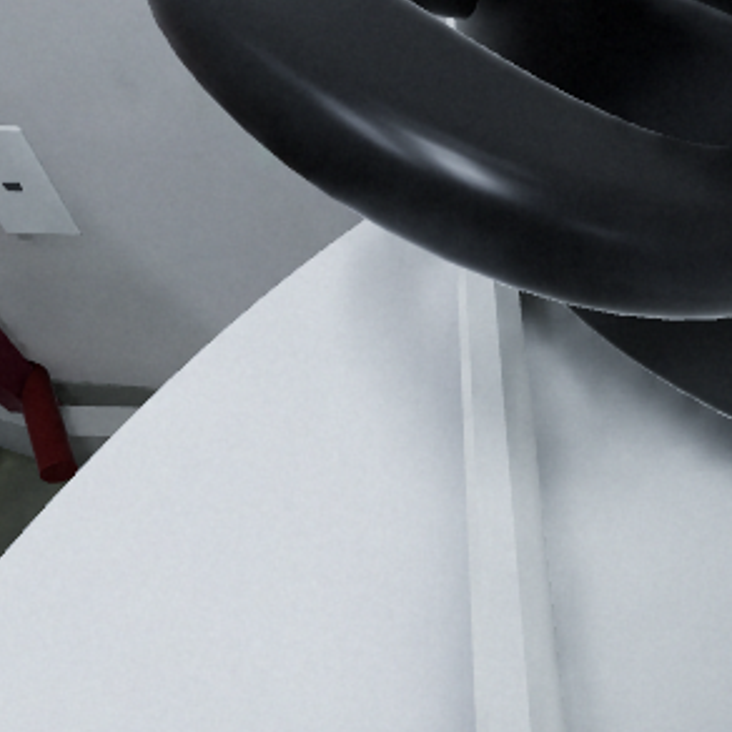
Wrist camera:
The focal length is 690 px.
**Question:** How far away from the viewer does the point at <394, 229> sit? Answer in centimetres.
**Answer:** approximately 6.9 cm

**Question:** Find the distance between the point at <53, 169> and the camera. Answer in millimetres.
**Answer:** approximately 700 mm

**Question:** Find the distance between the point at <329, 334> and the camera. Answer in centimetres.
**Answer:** approximately 20.4 cm

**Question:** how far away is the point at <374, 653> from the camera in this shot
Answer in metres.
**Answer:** approximately 0.146 m

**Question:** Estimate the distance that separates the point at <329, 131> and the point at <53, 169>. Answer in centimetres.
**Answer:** approximately 70.8 cm

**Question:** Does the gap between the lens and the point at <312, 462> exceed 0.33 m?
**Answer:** no

